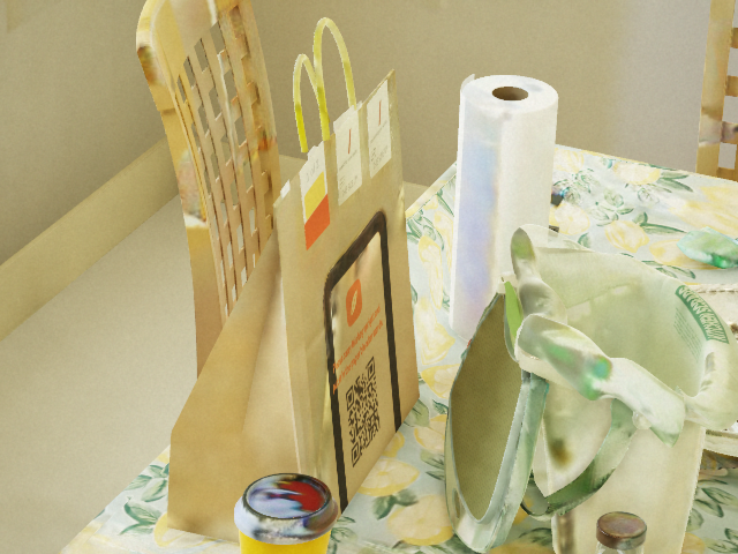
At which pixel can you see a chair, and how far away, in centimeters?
[162, 31], 322.5 centimeters

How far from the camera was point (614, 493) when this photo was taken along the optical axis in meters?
2.459

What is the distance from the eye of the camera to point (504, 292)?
8.323ft

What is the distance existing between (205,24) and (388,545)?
3.458 ft

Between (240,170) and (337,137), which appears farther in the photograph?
(240,170)

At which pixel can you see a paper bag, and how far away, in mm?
(316, 343), 2479 mm

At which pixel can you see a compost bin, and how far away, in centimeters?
(588, 375), 237.3 centimeters

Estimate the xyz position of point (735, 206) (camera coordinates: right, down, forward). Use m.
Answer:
(0.451, -0.087, 3.241)

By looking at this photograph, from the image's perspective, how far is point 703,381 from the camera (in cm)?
242.6

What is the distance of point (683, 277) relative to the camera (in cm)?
306.4

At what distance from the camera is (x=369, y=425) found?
8.680ft

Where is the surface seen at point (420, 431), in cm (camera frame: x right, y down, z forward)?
(5.3, 16.0, 273.3)

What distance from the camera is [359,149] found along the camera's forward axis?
2550mm

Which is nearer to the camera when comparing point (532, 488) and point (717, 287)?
point (532, 488)

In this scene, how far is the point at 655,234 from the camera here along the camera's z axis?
3162 mm

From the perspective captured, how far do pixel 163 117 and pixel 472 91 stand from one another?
500 mm

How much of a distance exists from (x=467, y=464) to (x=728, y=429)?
326 mm

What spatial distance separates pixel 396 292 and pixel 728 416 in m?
0.444

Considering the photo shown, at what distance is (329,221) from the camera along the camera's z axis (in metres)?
2.485
